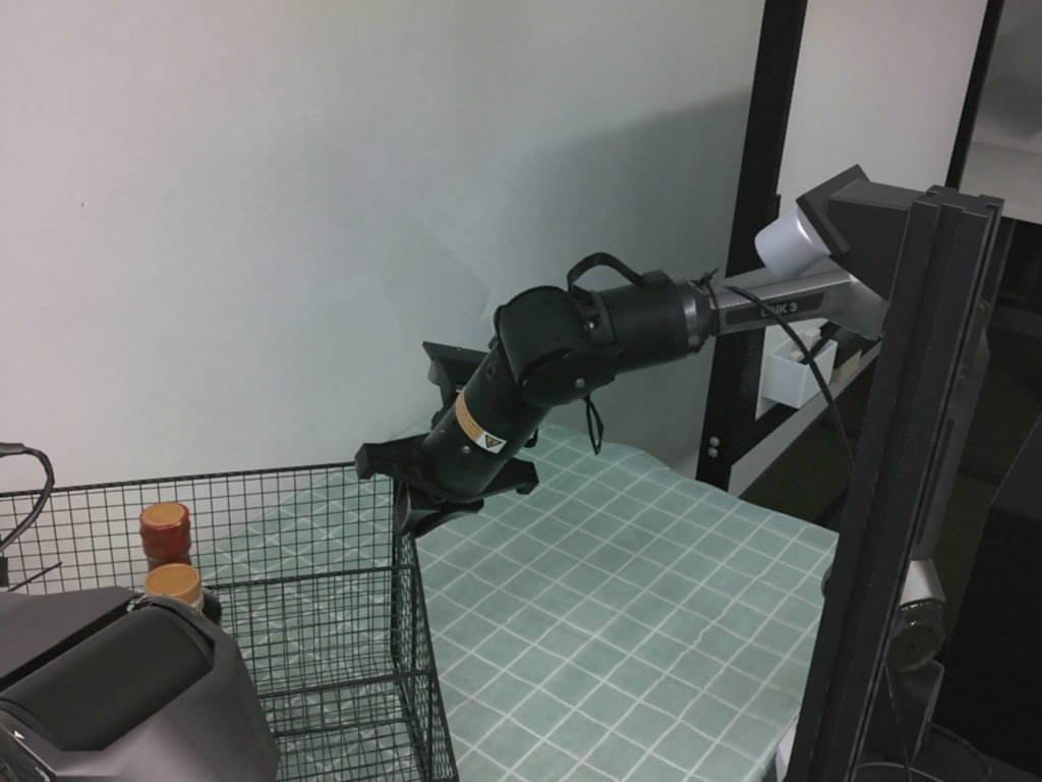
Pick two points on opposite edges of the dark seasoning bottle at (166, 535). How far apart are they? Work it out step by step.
Physical size: about 3.1 cm
Opposite edges: (141, 540), (190, 532)
Size in pixels = sqrt((190 - 141)^2 + (540 - 532)^2) = 50 px
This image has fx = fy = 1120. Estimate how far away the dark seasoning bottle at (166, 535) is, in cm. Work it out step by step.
Depth = focal length * physical size / size in pixels = 1120 * 3.1 / 50 = 69.4 cm
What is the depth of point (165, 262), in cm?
102.1
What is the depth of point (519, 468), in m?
0.853
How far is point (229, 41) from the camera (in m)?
1.006
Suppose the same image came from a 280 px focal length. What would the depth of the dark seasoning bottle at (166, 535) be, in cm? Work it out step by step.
Depth = focal length * physical size / size in pixels = 280 * 3.1 / 50 = 17.4 cm
